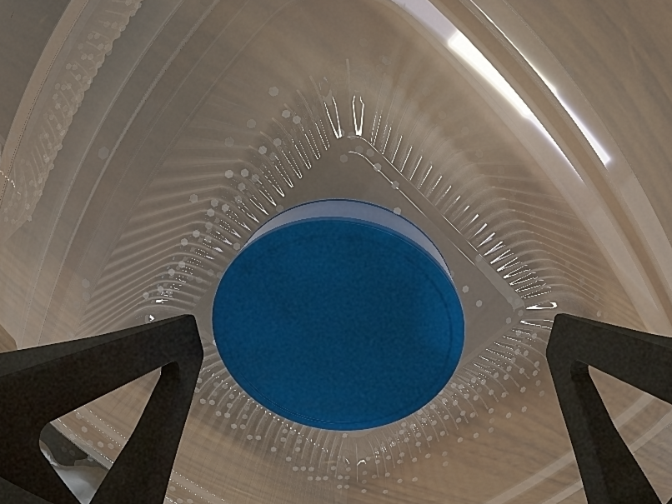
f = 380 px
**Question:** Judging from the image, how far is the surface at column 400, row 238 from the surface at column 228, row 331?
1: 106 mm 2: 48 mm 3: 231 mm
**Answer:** 2

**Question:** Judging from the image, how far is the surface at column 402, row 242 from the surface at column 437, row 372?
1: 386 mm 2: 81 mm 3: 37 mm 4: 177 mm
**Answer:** 3

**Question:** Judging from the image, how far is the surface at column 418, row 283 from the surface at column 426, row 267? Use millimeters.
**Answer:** 4 mm.

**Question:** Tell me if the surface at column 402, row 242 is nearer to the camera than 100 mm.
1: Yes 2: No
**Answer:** 1

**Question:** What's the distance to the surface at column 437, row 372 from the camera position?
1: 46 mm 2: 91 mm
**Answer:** 2

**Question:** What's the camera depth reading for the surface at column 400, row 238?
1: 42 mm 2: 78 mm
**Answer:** 2

